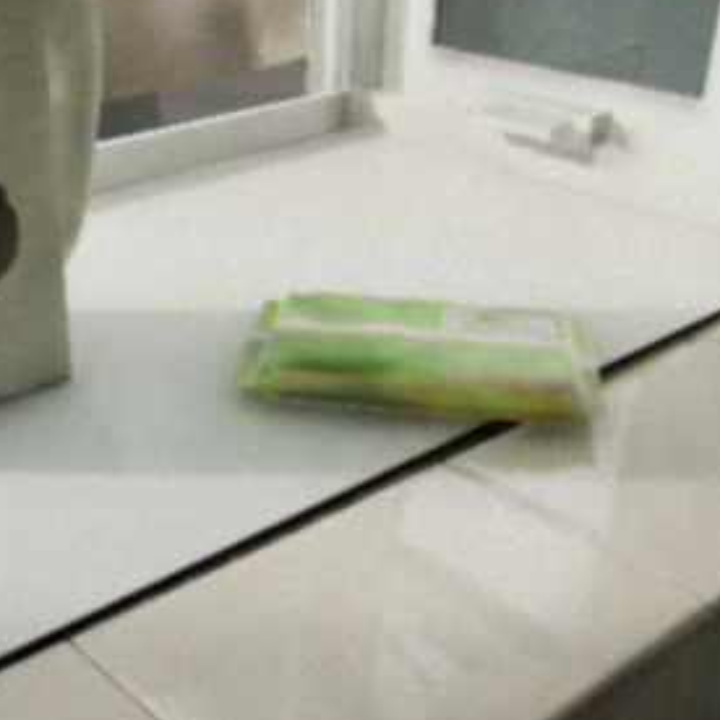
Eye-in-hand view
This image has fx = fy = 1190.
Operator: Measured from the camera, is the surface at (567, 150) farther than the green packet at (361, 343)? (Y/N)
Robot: Y
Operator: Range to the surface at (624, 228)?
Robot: 0.63 m
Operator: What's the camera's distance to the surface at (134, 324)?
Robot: 0.50 m
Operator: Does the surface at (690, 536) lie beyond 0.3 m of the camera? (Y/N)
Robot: Y
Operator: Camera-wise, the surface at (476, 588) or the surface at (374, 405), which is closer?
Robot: the surface at (476, 588)
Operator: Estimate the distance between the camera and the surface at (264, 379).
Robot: 0.44 m
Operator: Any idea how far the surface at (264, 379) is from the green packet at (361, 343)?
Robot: 0.04 m
